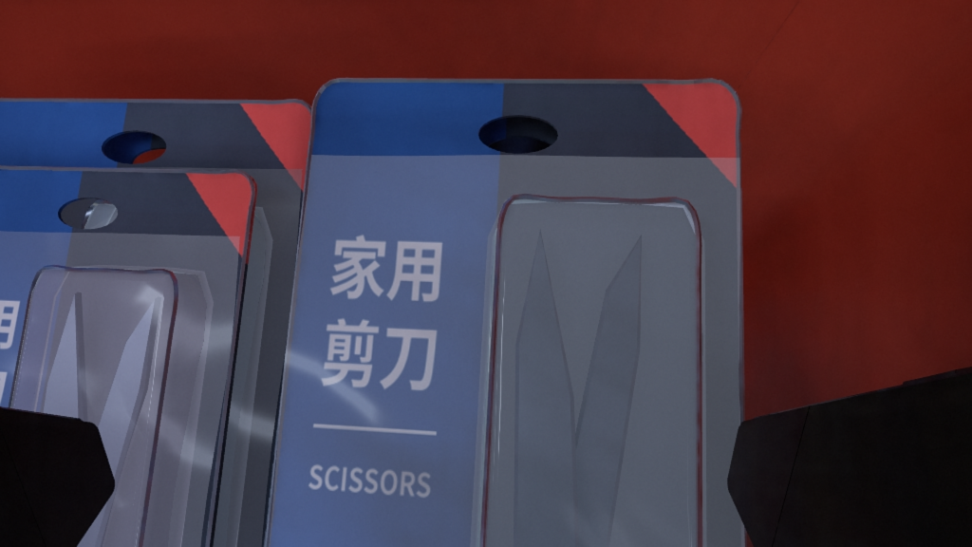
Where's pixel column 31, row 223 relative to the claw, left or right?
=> left
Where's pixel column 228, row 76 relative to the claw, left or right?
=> left
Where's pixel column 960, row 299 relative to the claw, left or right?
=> right
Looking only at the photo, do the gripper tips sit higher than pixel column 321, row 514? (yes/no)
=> yes
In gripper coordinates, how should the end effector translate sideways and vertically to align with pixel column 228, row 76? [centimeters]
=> left by 8.8 centimeters and up by 2.1 centimeters
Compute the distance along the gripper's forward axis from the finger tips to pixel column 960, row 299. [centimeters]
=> 4.5 centimeters
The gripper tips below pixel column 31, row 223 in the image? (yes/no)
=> yes
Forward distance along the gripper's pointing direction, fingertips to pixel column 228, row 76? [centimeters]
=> 18.1 centimeters
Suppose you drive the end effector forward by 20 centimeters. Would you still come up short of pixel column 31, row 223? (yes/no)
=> no
